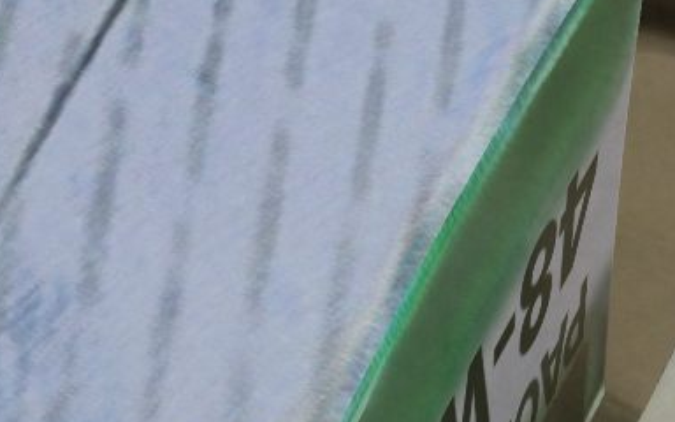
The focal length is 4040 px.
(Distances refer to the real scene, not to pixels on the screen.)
Query: Between the spot at (132, 326) and the spot at (250, 241), how far is it?
Result: about 0.06 metres
Query: Range to the spot at (304, 21)?
Result: about 1.46 metres
Query: Not the pixel distance, the real one: how far is the spot at (304, 21) from the spot at (51, 303)?
Result: about 0.16 metres
Query: does the spot at (132, 326) exceed 3 metres in distance from the camera
(yes/no)
Result: no
Query: Need depth of the spot at (206, 169) from the camera.
Result: about 1.41 metres
Query: I'm wondering how far the spot at (449, 392) is from the spot at (470, 14).
Result: about 0.14 metres
Query: What's the z-distance of the spot at (51, 303) from the camera?
Result: about 1.36 metres
Query: Estimate the distance from the camera to the spot at (250, 241).
Result: about 1.38 metres
